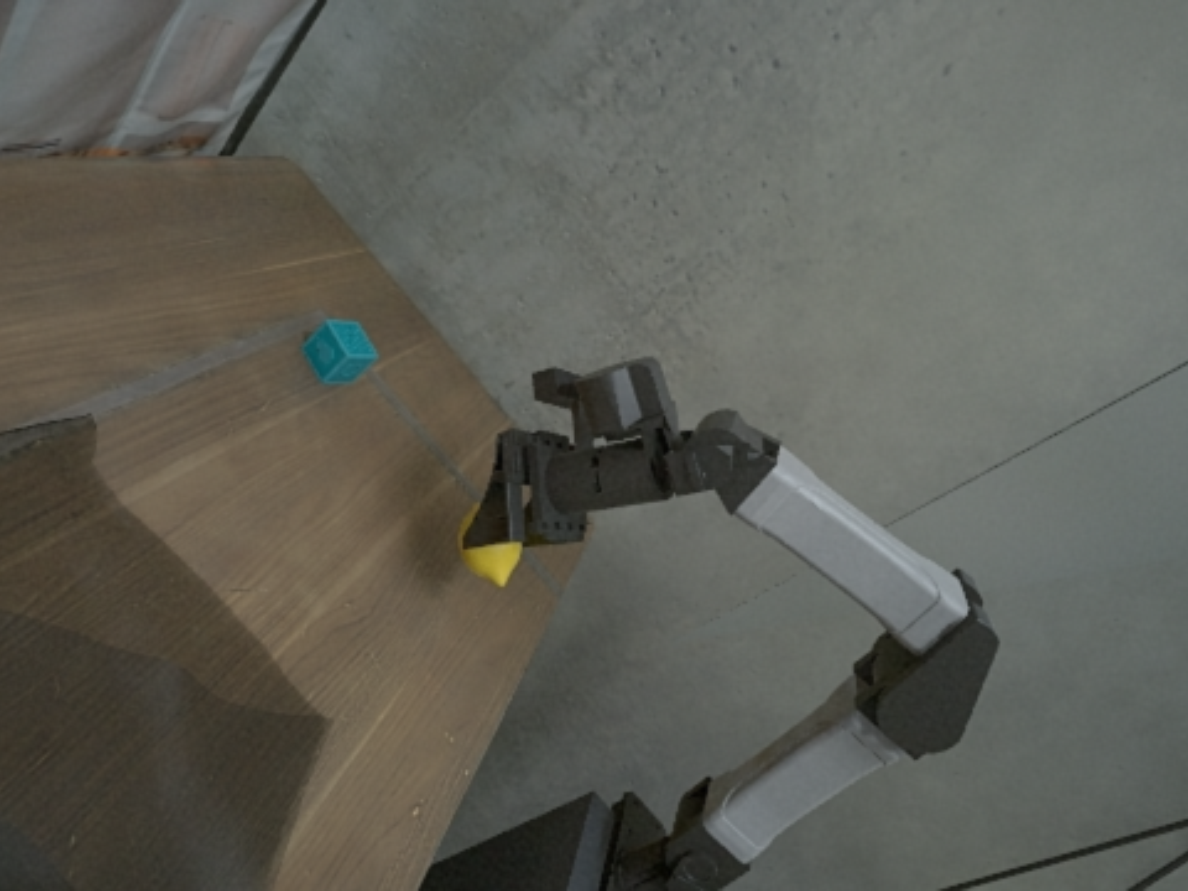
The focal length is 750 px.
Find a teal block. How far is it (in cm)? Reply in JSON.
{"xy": [347, 350], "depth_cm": 86.5}
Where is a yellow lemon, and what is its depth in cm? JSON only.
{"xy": [486, 565], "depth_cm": 71.2}
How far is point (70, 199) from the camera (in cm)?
74.9
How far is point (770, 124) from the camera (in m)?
0.949
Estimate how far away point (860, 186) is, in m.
0.944
